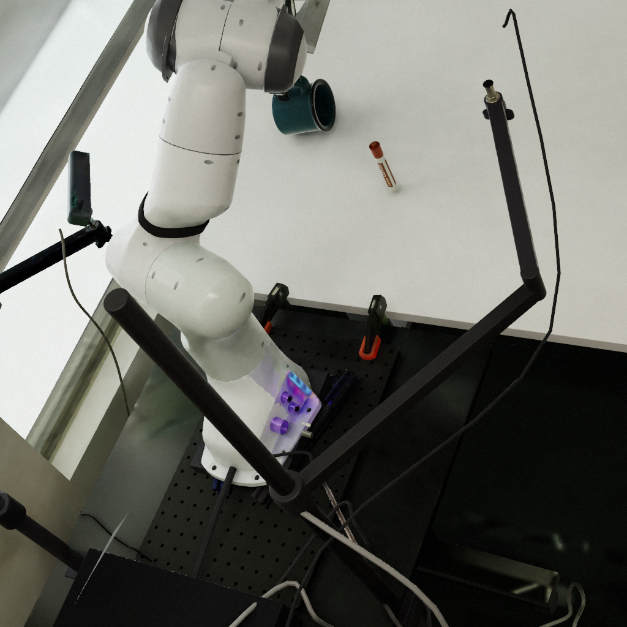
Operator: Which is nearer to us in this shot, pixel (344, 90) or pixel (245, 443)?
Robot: pixel (245, 443)
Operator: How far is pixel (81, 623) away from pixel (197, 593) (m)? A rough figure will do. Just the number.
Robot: 0.2
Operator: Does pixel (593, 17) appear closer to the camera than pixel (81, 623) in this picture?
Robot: no
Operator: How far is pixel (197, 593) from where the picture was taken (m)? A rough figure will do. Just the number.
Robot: 1.6
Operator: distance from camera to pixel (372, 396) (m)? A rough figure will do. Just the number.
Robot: 1.8
